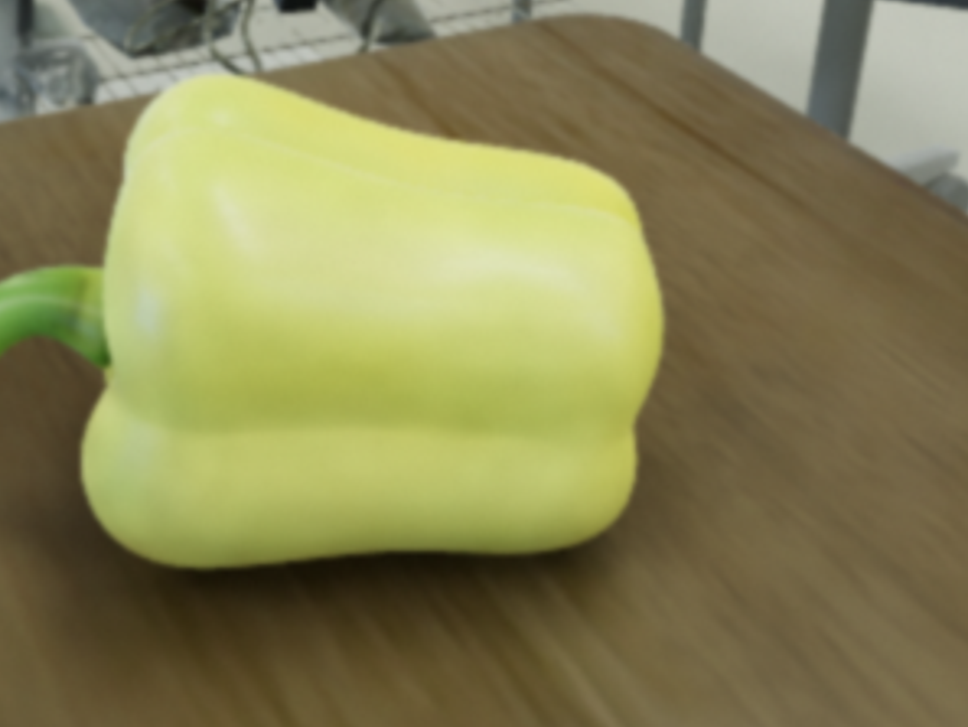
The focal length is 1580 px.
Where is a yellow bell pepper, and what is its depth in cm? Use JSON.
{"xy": [516, 295], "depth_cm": 14.9}
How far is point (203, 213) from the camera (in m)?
0.142
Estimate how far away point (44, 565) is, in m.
0.167
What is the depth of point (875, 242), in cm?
22.8
